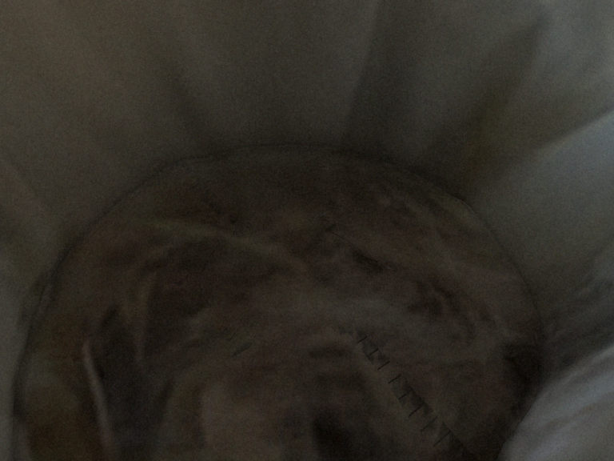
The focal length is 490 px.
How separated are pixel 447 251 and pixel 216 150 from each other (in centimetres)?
9.5

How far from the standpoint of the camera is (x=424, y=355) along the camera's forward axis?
117 millimetres

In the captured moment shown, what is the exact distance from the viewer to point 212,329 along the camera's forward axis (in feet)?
0.40

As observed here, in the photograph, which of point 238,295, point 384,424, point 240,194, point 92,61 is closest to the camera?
point 384,424

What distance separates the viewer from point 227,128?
189 mm

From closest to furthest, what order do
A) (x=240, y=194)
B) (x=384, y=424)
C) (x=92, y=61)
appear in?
(x=384, y=424)
(x=92, y=61)
(x=240, y=194)

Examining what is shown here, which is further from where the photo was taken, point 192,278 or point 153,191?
point 153,191

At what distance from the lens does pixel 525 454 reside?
89 mm

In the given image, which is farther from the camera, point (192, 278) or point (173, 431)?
point (192, 278)

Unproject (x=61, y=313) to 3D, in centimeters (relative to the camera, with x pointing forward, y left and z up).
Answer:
(13.5, 6.5, -2.2)

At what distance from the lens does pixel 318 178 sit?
18.0 centimetres

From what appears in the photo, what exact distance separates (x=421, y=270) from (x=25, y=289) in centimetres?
10.8

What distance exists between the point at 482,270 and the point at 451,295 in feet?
0.06

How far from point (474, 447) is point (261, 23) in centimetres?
14.6

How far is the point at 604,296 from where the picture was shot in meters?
0.11

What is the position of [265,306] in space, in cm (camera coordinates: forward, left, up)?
(12.6, 1.0, -1.9)

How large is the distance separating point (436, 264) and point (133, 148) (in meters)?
0.11

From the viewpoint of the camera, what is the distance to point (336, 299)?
12.8cm

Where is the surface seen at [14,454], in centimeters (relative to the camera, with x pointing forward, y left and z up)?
(11.0, 6.2, -4.8)

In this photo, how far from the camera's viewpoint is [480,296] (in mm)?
137

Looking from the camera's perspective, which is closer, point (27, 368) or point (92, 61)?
point (27, 368)

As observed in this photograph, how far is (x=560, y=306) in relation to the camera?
0.13 m

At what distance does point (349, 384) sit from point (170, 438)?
39 millimetres
